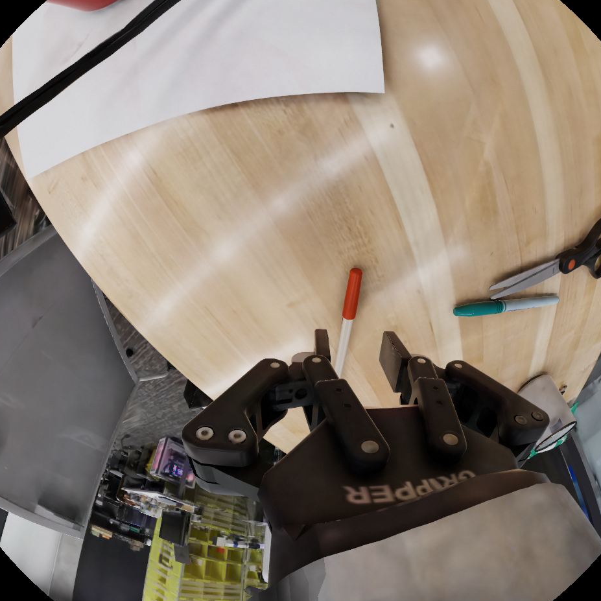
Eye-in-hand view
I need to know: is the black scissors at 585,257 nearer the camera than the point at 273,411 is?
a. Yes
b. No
b
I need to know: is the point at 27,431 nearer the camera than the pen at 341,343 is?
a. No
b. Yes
a
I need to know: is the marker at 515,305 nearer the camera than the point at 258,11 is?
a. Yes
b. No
b
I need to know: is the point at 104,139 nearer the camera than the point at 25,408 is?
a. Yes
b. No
a
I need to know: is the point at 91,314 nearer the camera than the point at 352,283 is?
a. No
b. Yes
a
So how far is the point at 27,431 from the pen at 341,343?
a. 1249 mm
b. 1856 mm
a
